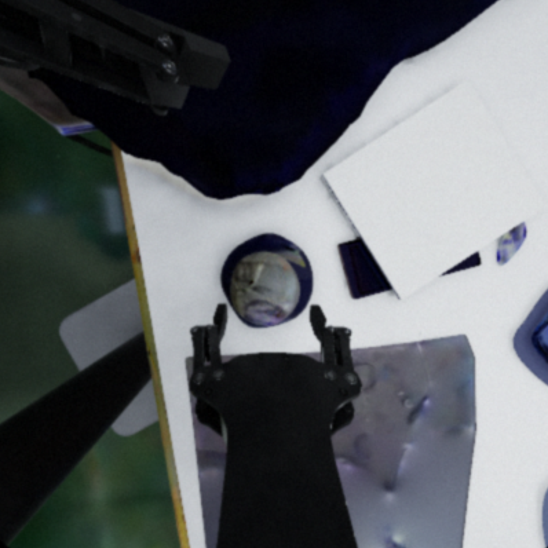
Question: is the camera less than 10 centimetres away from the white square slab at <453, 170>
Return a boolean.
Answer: False

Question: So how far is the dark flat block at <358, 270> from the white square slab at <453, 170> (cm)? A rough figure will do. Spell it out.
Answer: Sixteen centimetres.

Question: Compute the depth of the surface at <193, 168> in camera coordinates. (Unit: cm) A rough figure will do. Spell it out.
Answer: Twenty centimetres.

